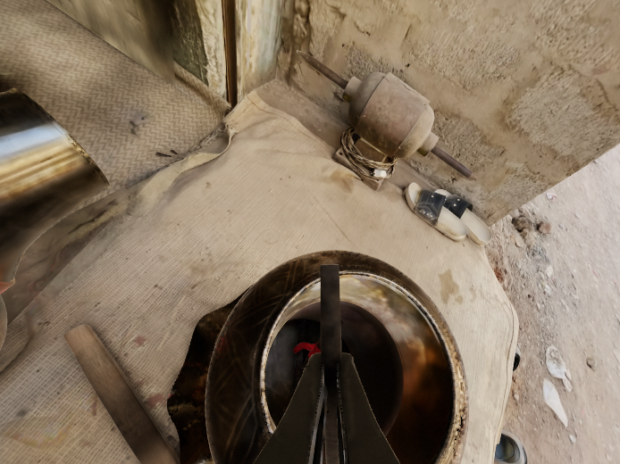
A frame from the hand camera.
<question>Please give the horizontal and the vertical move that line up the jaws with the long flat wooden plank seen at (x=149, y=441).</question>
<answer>To face the long flat wooden plank seen at (x=149, y=441) head-on, the hand should translate 0.255 metres left and 0.312 metres down.</answer>
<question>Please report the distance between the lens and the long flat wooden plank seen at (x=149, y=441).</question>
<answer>From the look of it, the long flat wooden plank seen at (x=149, y=441) is 0.344 metres from the camera.</answer>
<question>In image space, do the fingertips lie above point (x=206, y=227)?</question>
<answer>No.</answer>
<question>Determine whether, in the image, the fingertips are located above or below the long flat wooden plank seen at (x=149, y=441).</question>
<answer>In the image, the fingertips are above the long flat wooden plank seen at (x=149, y=441).</answer>
